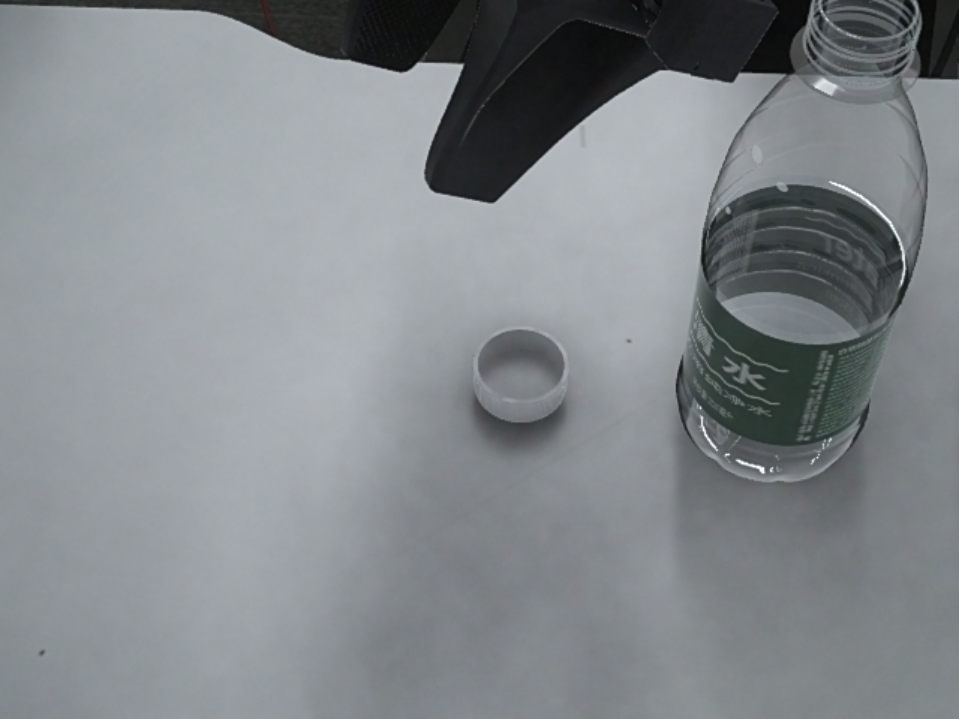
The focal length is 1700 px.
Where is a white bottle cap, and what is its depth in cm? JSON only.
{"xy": [502, 375], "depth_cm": 56.3}
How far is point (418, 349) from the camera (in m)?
0.572
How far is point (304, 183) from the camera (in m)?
0.616
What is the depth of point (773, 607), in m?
0.515
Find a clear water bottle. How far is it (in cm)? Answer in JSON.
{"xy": [812, 345], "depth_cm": 47.4}
